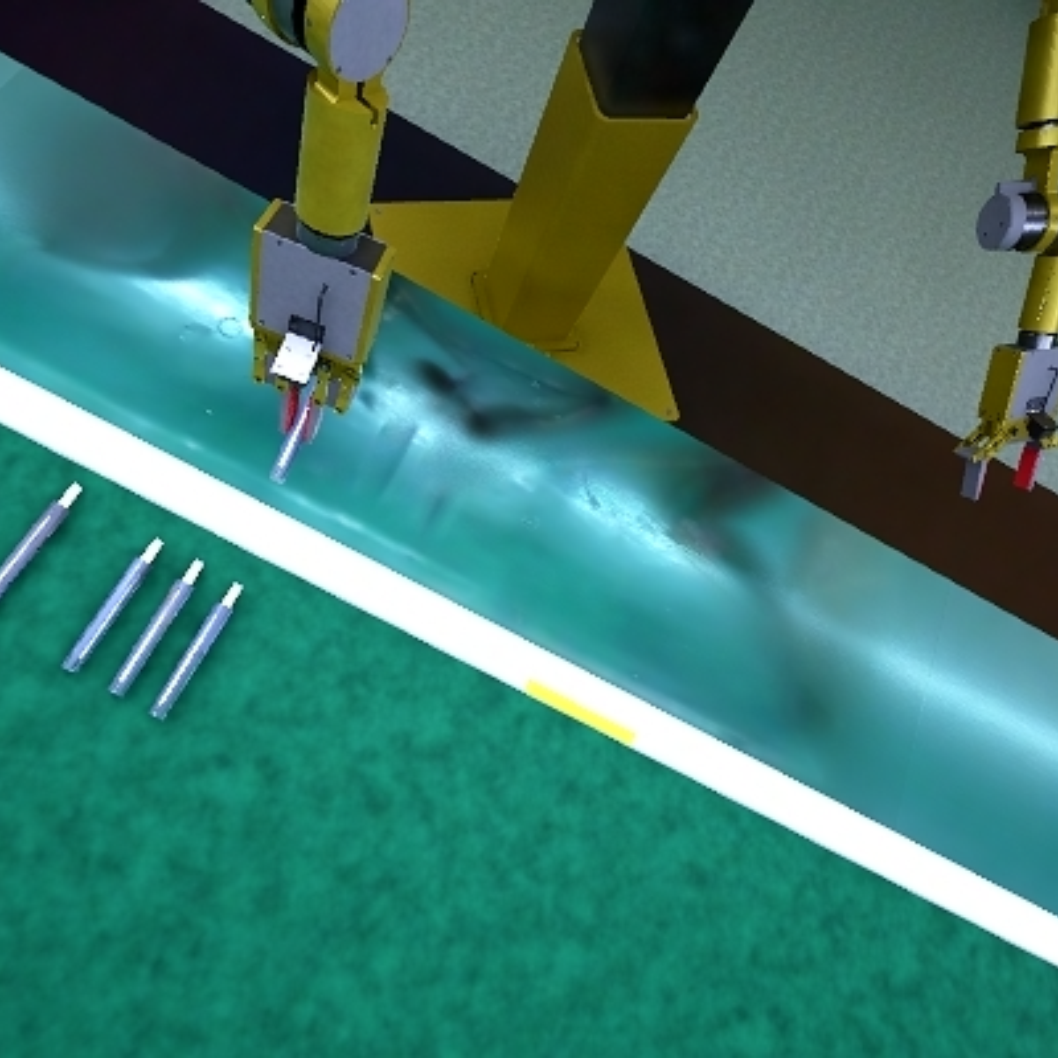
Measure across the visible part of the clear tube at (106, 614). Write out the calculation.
True span ≈ 13.2 cm
Opposite edges: (68, 668), (160, 540)
Span in pixels = sqrt((160 - 68)^2 + (668 - 540)^2) = 158 px
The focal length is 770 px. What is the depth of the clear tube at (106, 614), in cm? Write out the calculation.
Depth = focal length * true span / span in pixels = 770 * 13.2 / 158 = 64.3 cm
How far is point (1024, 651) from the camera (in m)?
0.926
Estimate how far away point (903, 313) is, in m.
2.083
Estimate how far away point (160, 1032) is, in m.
0.610
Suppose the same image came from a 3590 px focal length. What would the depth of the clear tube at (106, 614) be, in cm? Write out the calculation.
Depth = focal length * true span / span in pixels = 3590 * 13.2 / 158 = 299.9 cm
